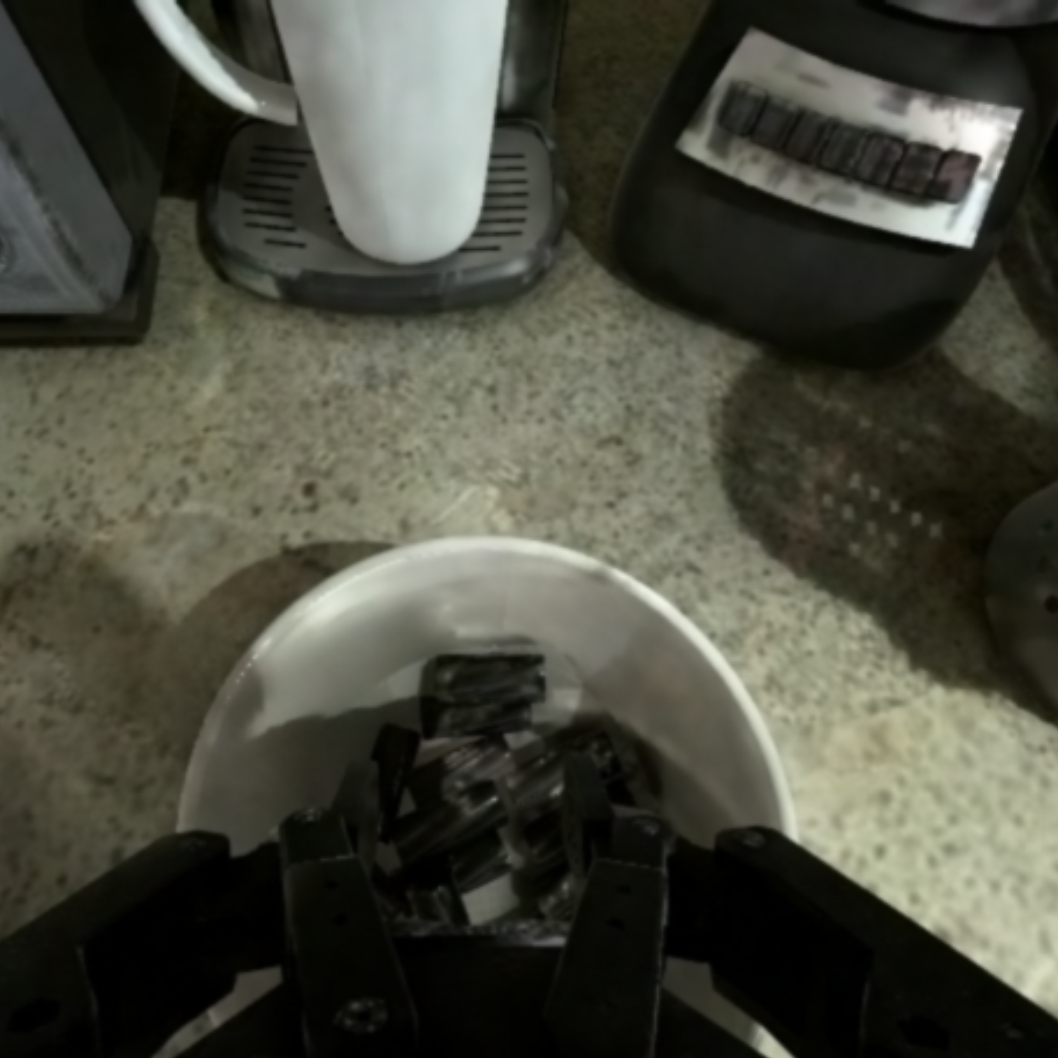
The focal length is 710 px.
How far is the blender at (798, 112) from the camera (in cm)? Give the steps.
Actual size ≈ 14.0 cm
Edge pixels: (677, 59), (1018, 209)
Apparent size = √((1018 − 677)² + (209 − 59)²) = 373 px
Depth = focal length × actual size / apparent size = 710 × 14.0 / 373 = 26.6 cm
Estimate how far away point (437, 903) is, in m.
0.212
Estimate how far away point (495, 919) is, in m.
0.236
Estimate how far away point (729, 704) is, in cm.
19.4
